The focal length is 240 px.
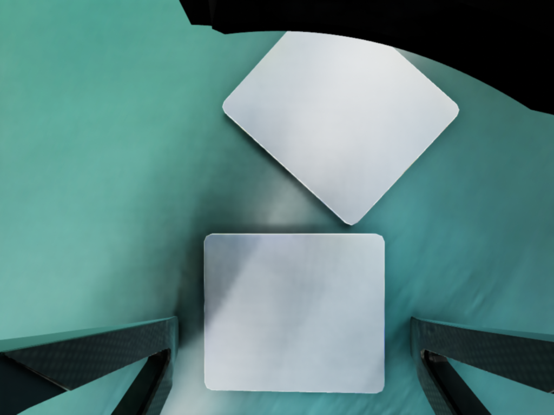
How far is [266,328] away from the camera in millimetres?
88

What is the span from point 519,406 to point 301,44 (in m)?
0.156

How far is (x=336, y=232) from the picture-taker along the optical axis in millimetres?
91

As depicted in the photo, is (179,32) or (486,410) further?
(179,32)

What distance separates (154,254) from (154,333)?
31mm

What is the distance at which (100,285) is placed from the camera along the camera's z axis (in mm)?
94

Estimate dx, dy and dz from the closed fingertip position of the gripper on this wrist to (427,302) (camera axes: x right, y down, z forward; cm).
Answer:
(5.1, -1.2, 0.1)

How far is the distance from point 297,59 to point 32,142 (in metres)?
0.107

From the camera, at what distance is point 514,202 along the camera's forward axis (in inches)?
3.52

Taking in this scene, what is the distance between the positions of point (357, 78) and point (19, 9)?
13.4 cm

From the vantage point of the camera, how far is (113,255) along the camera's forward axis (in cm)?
9.4

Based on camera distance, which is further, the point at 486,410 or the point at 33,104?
the point at 33,104

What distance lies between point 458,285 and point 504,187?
40 mm

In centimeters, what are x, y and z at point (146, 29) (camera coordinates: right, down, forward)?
(-5.0, -6.9, 9.3)

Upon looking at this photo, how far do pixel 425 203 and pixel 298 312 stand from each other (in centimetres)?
6.2

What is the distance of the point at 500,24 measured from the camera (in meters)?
0.014

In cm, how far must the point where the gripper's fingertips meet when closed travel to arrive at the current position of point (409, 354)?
4.5

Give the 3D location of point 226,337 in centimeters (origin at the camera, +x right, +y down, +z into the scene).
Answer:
(-1.9, 4.8, 8.9)

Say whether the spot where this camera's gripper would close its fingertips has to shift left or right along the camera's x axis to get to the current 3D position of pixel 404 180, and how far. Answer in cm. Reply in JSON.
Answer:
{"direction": "right", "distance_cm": 4.2}

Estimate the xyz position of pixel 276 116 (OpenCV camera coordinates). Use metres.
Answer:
(0.000, -0.033, 0.088)

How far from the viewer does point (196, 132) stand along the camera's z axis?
0.304 ft

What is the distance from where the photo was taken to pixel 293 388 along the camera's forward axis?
8.8cm

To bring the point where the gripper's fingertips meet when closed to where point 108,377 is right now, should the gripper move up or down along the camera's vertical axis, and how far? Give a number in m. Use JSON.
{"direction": "down", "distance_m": 0.019}

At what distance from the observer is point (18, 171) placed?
0.311 ft
